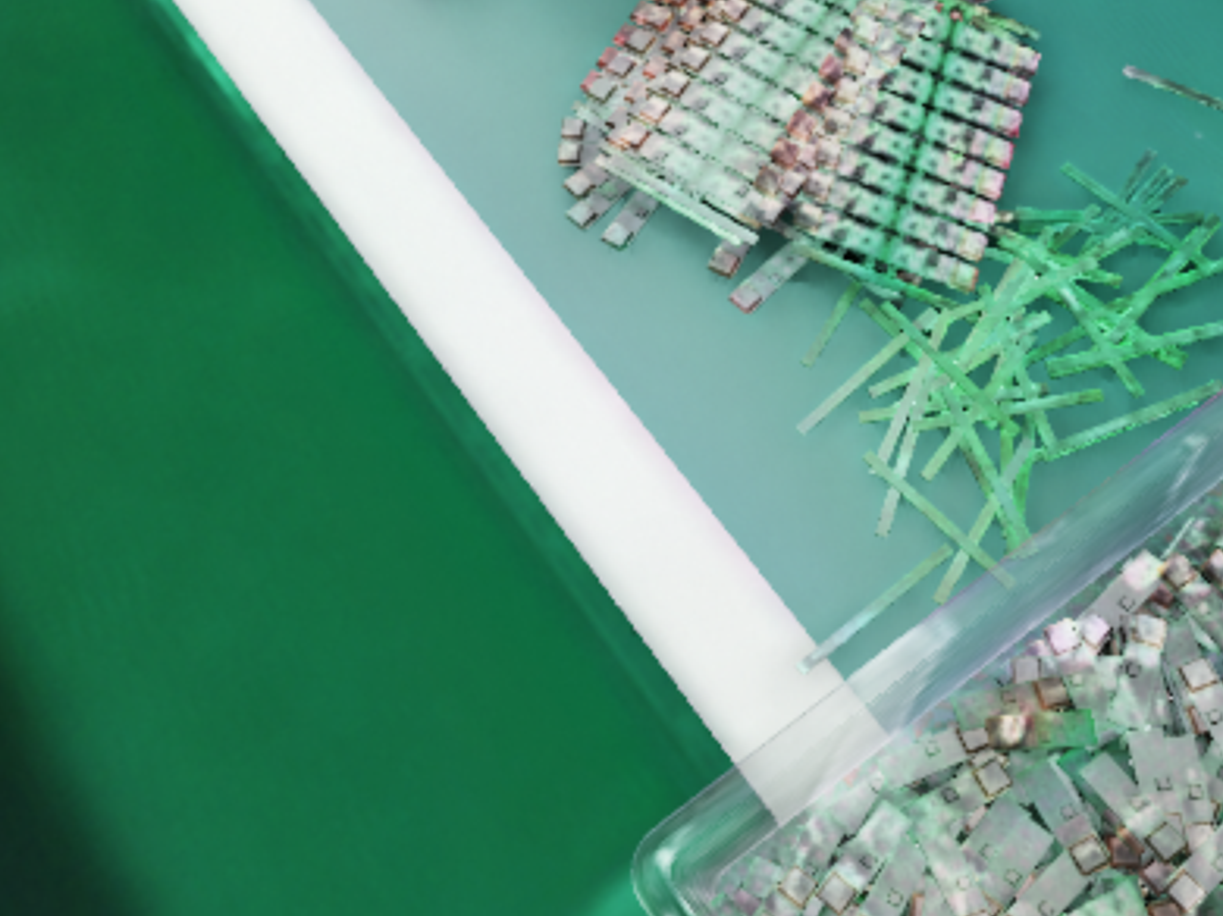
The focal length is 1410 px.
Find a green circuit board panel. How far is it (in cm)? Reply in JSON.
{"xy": [832, 189], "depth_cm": 46.8}
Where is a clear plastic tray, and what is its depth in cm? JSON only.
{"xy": [876, 701], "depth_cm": 39.5}
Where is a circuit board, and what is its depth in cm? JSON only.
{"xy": [970, 901], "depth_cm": 38.1}
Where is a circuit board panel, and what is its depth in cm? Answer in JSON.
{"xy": [785, 152], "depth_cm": 46.9}
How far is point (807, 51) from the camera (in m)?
0.49
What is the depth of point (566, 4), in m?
0.53
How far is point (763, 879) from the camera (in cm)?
39.2
